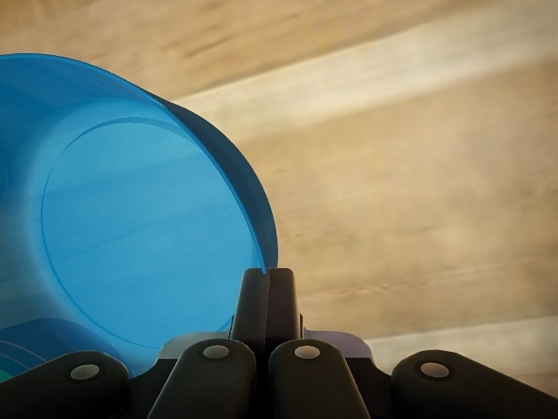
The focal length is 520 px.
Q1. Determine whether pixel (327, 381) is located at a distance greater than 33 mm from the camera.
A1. Yes.

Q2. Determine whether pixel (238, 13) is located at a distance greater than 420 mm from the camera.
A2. No.

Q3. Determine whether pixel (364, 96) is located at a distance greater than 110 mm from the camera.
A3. Yes.

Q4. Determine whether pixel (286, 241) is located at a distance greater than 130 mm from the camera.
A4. Yes.

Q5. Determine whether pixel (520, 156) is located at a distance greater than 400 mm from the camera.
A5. No.

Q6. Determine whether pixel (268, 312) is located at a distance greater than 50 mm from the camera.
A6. Yes.

